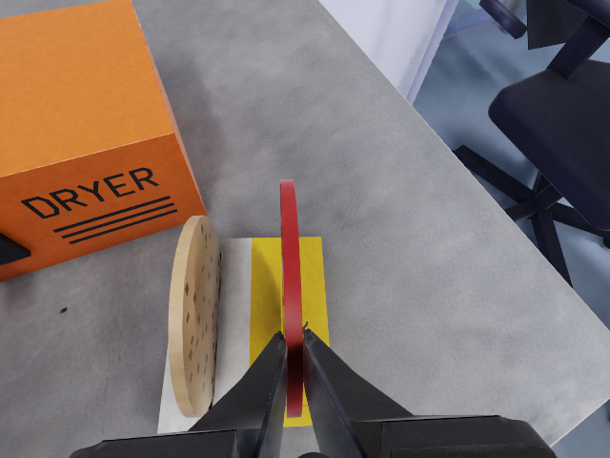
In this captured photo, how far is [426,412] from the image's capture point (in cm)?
24.5

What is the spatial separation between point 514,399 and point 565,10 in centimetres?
108.1

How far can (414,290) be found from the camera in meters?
0.28

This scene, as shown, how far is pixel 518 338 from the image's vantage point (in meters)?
0.27

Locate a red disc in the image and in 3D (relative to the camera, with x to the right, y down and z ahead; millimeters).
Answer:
[295,330], at (-3, 35, 120)

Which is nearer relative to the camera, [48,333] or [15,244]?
[15,244]

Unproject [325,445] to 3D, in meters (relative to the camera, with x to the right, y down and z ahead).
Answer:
(0.006, 0.059, 0.095)

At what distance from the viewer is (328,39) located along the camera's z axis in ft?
1.37

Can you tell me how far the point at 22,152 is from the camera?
19.5 cm

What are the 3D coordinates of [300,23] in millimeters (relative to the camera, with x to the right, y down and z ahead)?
(-5, -253, 428)

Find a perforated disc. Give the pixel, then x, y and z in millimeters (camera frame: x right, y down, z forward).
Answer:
(202,318), at (-56, 49, 191)

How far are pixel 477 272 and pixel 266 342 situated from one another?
0.19 meters

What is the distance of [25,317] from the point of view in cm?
25.7

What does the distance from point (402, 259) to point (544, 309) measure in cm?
12.0

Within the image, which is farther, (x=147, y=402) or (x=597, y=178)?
(x=597, y=178)

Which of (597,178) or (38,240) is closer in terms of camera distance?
(38,240)

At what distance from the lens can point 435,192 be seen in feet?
1.08

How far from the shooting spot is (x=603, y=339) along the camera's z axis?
27.6 cm

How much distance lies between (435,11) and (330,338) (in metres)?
1.04
